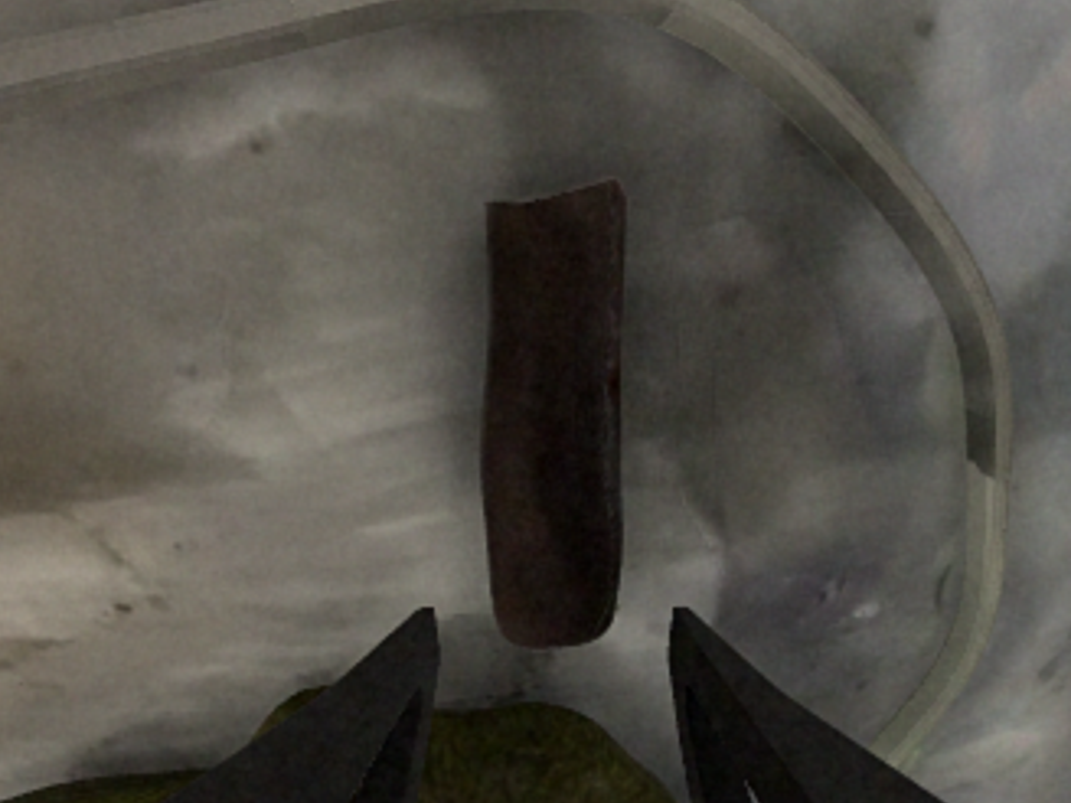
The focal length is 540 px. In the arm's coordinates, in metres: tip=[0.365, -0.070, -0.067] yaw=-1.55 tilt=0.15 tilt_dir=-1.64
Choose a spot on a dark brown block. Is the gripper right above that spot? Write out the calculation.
Dark brown block: pixel (566, 461)
Going straight down, the gripper lands at: (547, 598)
Gap right in the image ≈ 0.005 m
Gap up in the image ≈ 0.034 m
Image right, in the arm's axes = (cos(yaw), sin(yaw)) = (cos(-1.55), sin(-1.55)) = (0.021, -1.000)
Image up, in the arm's axes = (-sin(yaw), cos(yaw)) = (1.000, 0.021)
Move = gap right × image right + gap up × image up = 0.005 × (0.021, -1.000) + 0.034 × (1.000, 0.021) = (0.034, -0.004) m
Target = tip + move = (0.365, -0.070) + (0.034, -0.004) = (0.399, -0.074) m
Length of the move = √(0.034² + (-0.004)²) = 0.034 m
Lined up (within 0.02 m)? 0.034 ≥ 0.02, so no
